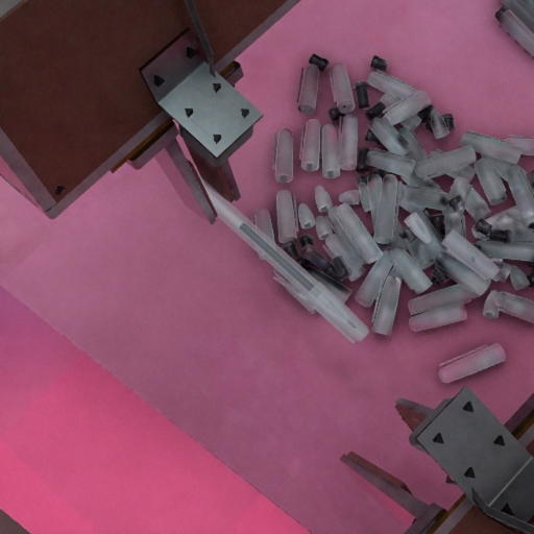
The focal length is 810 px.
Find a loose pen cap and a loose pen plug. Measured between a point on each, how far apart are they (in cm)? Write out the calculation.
Loose pen cap: pixel (388, 197), depth ≈ 46.6 cm
Loose pen plug: pixel (342, 271), depth ≈ 46.4 cm
Offset in the image plane ≈ 5.0 cm
Depth offset = 46.6 - 46.4 = 0.2 cm
Distance = sqrt(offset in the image plane^2 + depth offset^2) = sqrt(5.0^2 + 0.2^2) = 5.0 cm
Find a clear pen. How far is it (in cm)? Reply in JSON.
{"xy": [256, 235], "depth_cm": 41.3}
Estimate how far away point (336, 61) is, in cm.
52.9
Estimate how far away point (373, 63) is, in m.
0.520
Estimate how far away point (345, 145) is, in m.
0.497
